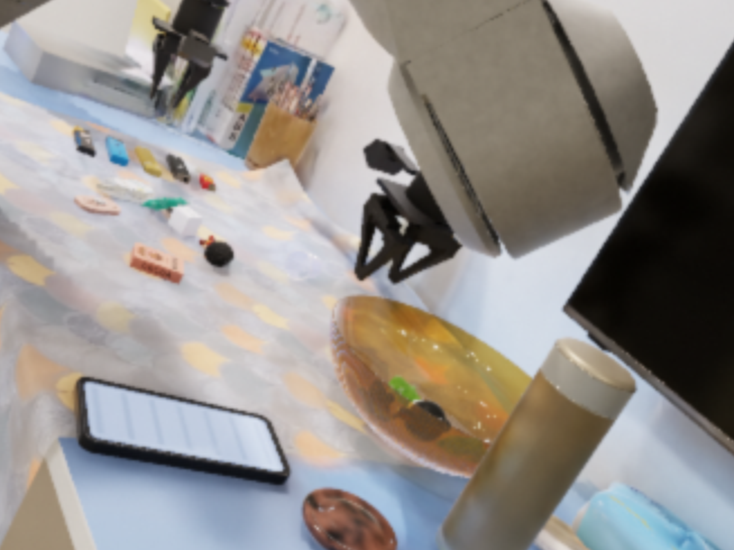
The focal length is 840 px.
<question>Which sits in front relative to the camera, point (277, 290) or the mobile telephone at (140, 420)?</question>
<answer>The mobile telephone at (140, 420)</answer>
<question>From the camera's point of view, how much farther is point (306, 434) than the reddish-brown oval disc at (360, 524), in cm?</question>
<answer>11.7 cm</answer>
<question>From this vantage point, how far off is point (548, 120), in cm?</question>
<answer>33.8 cm</answer>
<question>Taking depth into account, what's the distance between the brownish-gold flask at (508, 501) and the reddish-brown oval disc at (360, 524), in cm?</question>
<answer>11.5 cm</answer>
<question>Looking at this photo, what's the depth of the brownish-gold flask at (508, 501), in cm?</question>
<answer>64.3 cm</answer>
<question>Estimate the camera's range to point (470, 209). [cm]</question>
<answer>35.9 cm</answer>
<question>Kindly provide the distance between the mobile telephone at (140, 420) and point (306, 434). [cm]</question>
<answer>16.9 cm</answer>
